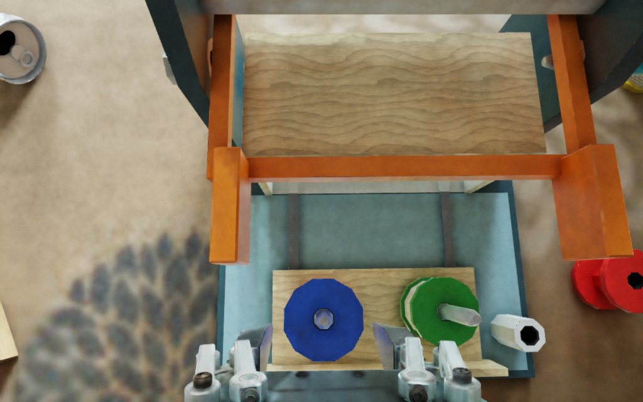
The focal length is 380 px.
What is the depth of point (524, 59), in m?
0.231
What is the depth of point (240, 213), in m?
0.169
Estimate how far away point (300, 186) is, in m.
0.322
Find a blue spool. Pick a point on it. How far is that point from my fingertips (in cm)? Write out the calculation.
Where the fingertips would meet: pixel (322, 327), depth ~ 22.7 cm
Blue spool: pixel (307, 304), depth ~ 22.1 cm
Ahead = object depth - fingertip depth = 22.1 - 22.7 = -0.6 cm
Right of the fingertips ~ -0.9 cm
Down from the fingertips ~ -1.5 cm
Total distance = sqrt(ahead**2 + right**2 + down**2) = sqrt((-0.6)**2 + (-0.9)**2 + (-1.5)**2) = 1.8 cm
